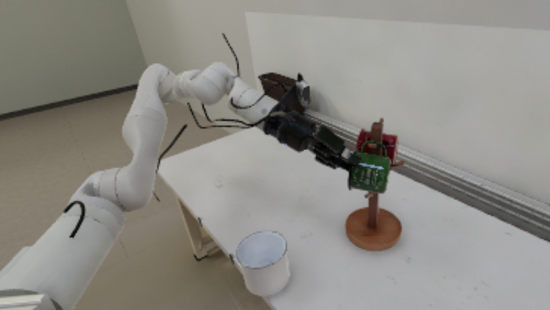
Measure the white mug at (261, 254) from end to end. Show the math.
Real span ≈ 13.8 cm
Edge pixels: (259, 231), (265, 296)
Apparent span = √((265 − 259)² + (296 − 231)²) = 65 px
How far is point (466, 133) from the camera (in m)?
1.067
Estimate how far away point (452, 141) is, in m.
1.117
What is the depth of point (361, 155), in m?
0.670
